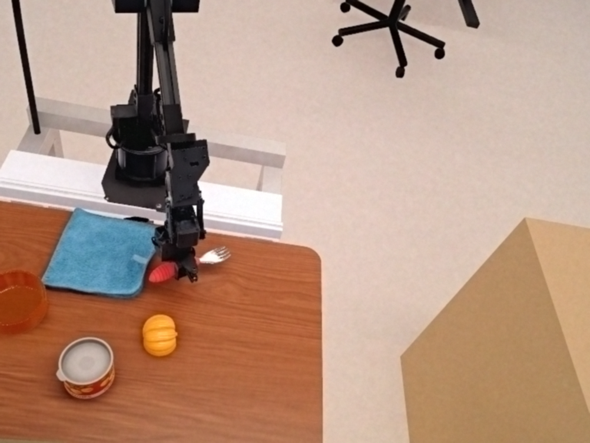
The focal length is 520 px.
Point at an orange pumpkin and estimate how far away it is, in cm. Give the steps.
Pixel: (160, 340)
Opposite edges: (160, 314), (160, 356)
Span in pixels = 356 − 314 = 42 px
True span ≈ 5.9 cm
Depth = focal length × true span / span in pixels = 520 × 5.9 / 42 = 73.0 cm
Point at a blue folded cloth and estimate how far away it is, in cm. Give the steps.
Pixel: (116, 261)
Opposite edges: (56, 245), (146, 266)
Span in pixels = √((146 − 56)² + (266 − 245)²) = 92 px
True span ≈ 14.2 cm
Depth = focal length × true span / span in pixels = 520 × 14.2 / 92 = 80.3 cm
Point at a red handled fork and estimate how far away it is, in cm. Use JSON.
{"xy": [162, 274], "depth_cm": 77.9}
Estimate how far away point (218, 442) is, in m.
0.697
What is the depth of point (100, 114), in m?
1.030
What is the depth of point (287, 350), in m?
0.802
